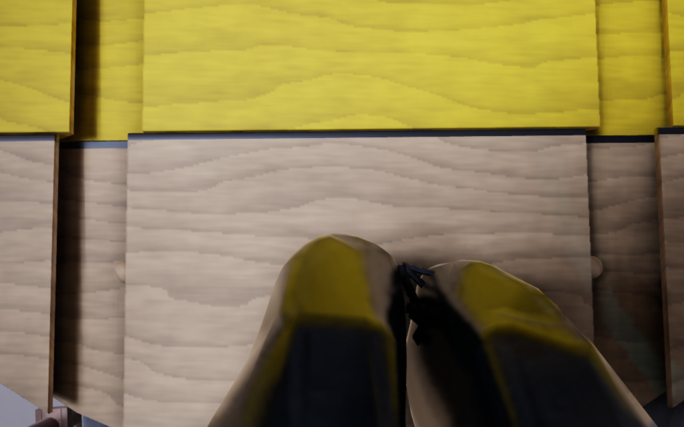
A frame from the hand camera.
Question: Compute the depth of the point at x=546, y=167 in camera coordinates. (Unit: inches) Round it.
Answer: 4 in

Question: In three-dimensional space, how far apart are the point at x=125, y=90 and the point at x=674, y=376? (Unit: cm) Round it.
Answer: 10 cm

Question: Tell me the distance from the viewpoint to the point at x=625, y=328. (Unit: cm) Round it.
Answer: 11 cm

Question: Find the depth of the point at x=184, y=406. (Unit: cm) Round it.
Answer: 11 cm

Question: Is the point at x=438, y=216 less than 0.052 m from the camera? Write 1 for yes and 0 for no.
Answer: 0

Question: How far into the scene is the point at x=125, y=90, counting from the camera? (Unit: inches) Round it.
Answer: 5 in

